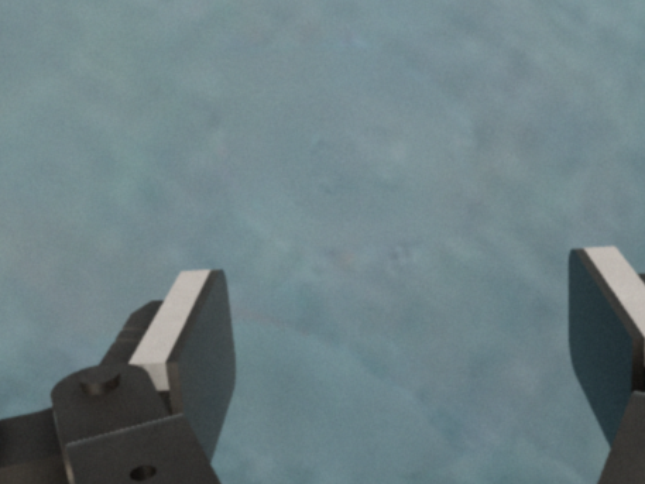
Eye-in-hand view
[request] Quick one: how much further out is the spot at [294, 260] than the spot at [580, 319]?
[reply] 0.117 m
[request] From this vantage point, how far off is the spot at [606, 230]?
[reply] 0.283 m
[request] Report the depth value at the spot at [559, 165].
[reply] 0.286 m
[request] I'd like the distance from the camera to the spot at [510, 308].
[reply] 0.271 m
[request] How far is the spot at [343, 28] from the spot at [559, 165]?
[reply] 0.080 m
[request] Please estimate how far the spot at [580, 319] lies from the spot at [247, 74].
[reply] 0.157 m
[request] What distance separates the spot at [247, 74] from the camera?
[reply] 0.276 m
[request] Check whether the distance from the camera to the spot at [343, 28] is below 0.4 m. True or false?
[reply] true
